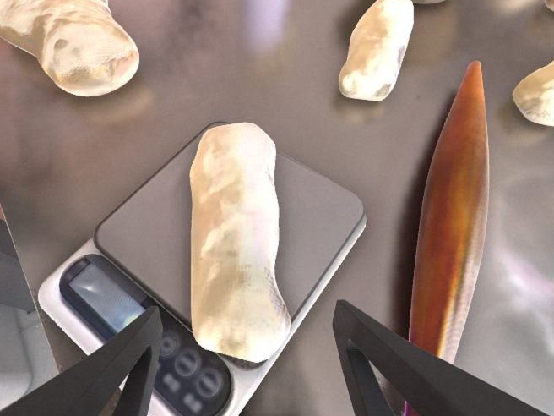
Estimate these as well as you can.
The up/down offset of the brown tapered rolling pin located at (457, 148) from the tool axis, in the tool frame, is 1.6 in up.
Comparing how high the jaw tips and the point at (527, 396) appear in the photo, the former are higher.
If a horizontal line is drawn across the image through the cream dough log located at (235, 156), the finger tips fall below it.
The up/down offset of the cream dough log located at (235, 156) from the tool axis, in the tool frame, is 1.8 in up.
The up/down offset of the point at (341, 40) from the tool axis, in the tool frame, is 4.7 in up.
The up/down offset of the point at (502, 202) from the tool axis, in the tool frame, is 0.1 in up.
